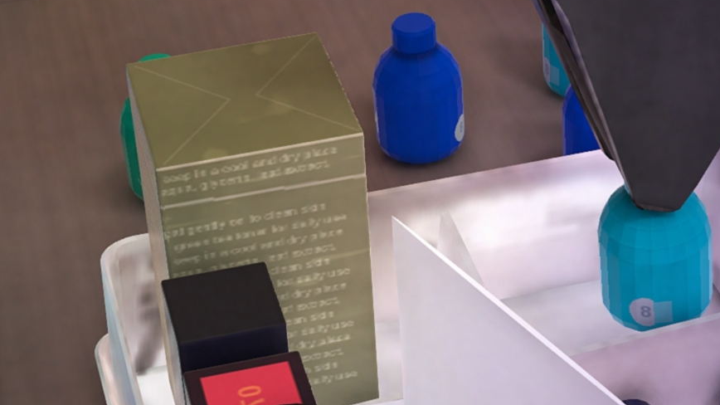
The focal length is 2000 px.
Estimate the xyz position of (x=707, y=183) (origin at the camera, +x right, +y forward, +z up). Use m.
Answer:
(0.091, 0.524, 0.005)

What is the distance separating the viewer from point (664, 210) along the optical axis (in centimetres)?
45.6

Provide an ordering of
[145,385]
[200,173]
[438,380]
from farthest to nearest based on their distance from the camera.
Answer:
1. [145,385]
2. [200,173]
3. [438,380]

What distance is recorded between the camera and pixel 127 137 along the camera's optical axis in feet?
1.88

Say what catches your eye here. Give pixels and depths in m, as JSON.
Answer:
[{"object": "blue bottle", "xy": [420, 97], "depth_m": 0.578}]

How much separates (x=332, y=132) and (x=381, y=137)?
17.0cm

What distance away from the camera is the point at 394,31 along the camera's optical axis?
0.58 metres

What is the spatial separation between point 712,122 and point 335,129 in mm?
84

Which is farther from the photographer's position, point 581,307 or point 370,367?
point 581,307

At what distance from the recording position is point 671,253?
1.508 ft

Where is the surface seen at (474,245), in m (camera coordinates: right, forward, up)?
(0.030, 0.518, -0.011)

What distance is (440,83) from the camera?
1.897ft

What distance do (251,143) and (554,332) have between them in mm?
126

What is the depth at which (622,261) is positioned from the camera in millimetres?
464

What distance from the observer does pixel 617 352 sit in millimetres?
459

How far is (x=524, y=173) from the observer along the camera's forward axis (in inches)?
20.22

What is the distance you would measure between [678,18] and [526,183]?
11.3 centimetres

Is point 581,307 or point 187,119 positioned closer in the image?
point 187,119
